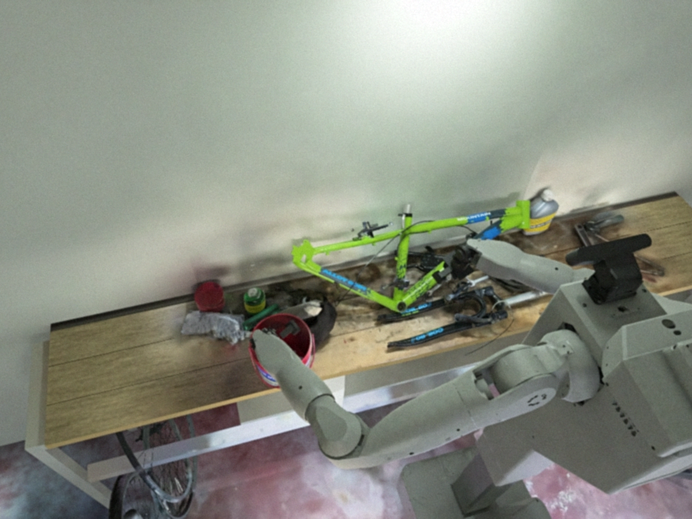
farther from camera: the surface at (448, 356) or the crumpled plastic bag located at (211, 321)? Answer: surface at (448, 356)
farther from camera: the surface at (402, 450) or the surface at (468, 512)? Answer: surface at (468, 512)
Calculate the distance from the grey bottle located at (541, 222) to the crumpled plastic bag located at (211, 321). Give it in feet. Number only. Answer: 4.5
